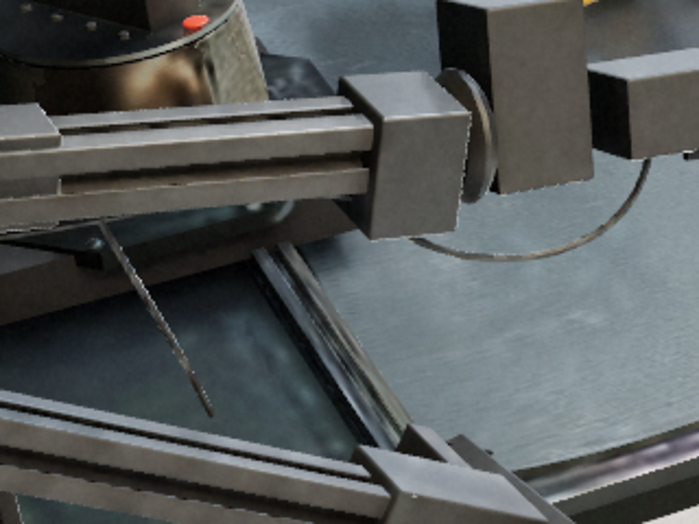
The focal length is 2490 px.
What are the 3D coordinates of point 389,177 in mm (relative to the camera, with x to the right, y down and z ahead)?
(11, -22, 661)

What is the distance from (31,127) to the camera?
24.60 inches

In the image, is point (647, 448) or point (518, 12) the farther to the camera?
point (647, 448)

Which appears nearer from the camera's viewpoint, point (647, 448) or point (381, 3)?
point (647, 448)

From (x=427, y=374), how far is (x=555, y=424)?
7.4 centimetres

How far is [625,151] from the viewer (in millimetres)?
690

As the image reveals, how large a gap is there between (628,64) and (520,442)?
1.210 ft

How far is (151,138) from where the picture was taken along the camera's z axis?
63.6 cm

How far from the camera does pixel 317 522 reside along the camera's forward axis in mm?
708

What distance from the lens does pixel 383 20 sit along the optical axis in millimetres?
1433

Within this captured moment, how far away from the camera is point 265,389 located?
3.653 feet

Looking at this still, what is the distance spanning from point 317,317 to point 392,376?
1.97 inches

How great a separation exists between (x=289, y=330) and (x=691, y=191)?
21.9 centimetres

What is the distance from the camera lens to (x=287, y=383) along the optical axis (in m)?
1.12

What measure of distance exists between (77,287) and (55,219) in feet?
1.75

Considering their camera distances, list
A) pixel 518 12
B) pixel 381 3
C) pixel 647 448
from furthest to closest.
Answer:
pixel 381 3
pixel 647 448
pixel 518 12

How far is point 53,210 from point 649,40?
2.565 feet

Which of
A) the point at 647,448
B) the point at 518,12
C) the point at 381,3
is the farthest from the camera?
the point at 381,3

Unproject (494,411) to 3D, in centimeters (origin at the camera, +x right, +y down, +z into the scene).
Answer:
(6.3, 6.5, 107.2)

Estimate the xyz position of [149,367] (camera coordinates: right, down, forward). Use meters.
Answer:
(-0.091, 0.048, 1.142)

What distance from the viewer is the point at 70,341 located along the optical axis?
1.17 metres

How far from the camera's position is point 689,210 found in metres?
1.20
